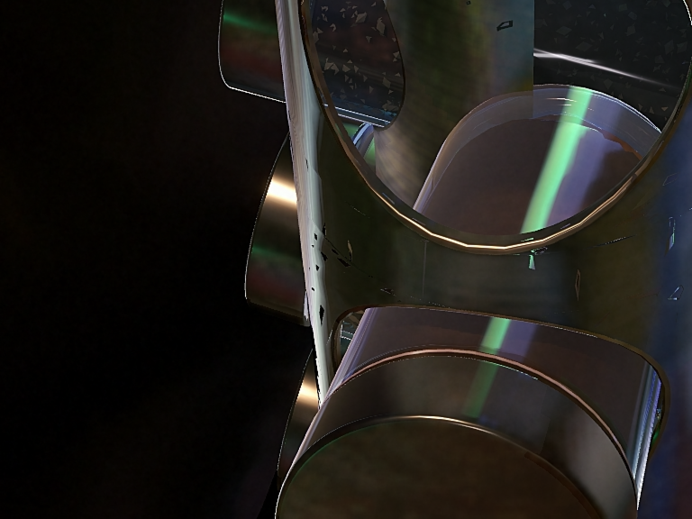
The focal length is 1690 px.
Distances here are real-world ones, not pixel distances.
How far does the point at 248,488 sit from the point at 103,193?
0.302 ft

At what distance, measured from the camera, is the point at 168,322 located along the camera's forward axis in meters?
0.481

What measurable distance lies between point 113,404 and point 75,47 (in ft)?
0.332

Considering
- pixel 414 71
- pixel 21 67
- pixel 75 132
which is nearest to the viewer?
pixel 414 71

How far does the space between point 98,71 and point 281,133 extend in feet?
0.207

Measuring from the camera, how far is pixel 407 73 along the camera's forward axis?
28.3 centimetres

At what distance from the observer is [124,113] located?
45.1 centimetres

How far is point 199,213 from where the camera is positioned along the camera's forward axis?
44.2 centimetres

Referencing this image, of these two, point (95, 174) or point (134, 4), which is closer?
point (134, 4)

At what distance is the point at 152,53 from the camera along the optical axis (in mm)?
429

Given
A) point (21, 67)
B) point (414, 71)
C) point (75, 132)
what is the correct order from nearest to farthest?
point (414, 71) < point (21, 67) < point (75, 132)

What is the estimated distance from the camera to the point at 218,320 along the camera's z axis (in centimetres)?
47.8

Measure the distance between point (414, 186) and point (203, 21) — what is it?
112mm

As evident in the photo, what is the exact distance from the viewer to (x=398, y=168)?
0.989ft

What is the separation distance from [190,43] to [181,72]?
0.49 inches

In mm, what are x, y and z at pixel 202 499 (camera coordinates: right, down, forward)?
(-38, 64, 448)

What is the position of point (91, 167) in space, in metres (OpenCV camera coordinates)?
(-0.070, -0.026, 0.467)

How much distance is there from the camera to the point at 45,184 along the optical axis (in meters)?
0.474

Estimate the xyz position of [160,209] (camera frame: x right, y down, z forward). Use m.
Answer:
(-0.050, -0.013, 0.455)

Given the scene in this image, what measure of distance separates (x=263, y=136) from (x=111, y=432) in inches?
4.12

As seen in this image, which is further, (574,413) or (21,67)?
(21,67)

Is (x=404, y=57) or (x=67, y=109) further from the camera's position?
(x=67, y=109)

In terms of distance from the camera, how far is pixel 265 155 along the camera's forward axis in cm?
41.6
